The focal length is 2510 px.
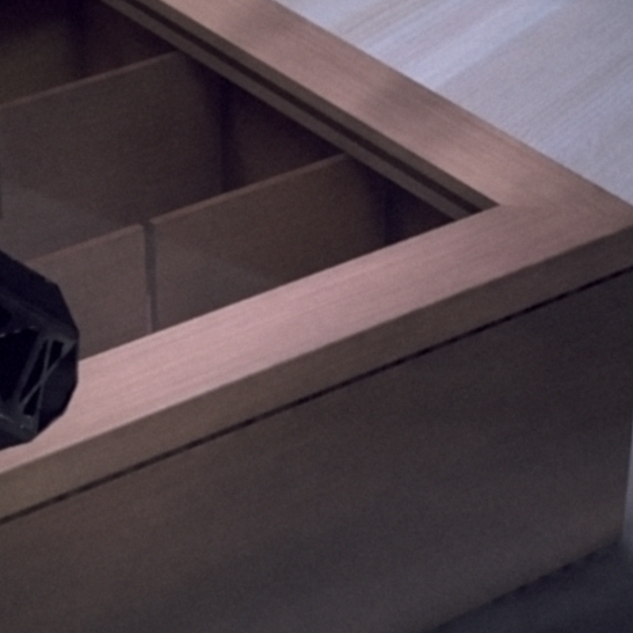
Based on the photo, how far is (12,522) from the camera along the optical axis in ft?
1.535

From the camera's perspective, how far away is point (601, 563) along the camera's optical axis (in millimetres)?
581

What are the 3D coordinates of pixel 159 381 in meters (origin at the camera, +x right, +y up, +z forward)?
(-0.030, -0.013, 0.487)

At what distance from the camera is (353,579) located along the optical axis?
53.6 cm

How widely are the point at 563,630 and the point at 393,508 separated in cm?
5.5

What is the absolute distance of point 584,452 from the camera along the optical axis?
0.566 m

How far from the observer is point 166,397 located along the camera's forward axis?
482 millimetres

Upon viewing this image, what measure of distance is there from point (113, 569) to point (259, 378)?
1.85 inches

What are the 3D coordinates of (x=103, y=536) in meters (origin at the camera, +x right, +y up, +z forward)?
(-0.041, -0.042, 0.484)

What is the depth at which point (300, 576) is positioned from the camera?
52.5cm

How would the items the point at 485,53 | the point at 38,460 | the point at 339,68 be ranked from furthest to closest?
the point at 485,53, the point at 339,68, the point at 38,460

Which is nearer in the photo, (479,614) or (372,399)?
(372,399)

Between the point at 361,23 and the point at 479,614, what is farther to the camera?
the point at 361,23

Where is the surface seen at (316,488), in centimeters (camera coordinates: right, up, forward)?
(0.0, -3.5, 51.6)

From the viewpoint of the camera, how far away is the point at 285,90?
1.986ft

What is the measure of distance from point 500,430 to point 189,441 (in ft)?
0.283

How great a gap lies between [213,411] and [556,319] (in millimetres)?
90

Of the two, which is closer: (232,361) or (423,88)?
(232,361)

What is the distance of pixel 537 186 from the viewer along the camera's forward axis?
55.6 centimetres

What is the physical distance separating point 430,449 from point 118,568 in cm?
7.9

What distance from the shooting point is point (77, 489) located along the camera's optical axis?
476mm

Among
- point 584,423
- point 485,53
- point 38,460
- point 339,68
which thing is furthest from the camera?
point 485,53
